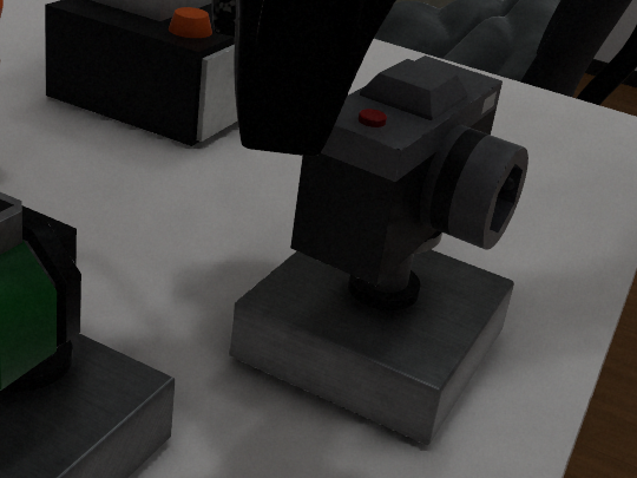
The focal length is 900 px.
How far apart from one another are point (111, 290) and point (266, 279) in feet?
0.234

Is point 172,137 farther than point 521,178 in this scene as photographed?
Yes

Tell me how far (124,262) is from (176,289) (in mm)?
30

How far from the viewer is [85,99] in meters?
0.521

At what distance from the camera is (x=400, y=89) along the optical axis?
29.9 centimetres

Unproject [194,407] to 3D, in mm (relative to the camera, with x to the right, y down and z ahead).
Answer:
(-43, 59, 330)

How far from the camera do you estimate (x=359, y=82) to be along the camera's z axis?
621 millimetres

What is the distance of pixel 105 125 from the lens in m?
0.514

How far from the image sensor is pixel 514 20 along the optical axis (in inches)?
66.21

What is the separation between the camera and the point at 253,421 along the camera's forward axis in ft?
1.073

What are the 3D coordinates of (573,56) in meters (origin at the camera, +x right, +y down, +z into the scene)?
(0.307, -0.219, 1.051)

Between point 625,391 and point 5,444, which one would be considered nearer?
point 5,444

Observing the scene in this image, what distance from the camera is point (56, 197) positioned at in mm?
442

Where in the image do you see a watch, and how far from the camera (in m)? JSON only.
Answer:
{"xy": [19, 292], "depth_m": 0.244}

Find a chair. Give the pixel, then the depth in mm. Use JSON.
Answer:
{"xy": [517, 28], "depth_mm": 1637}

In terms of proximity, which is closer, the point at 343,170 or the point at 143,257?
the point at 343,170

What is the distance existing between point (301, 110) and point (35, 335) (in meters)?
0.093

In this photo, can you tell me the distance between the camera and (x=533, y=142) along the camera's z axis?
56.9 centimetres

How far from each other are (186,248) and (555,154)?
0.843ft
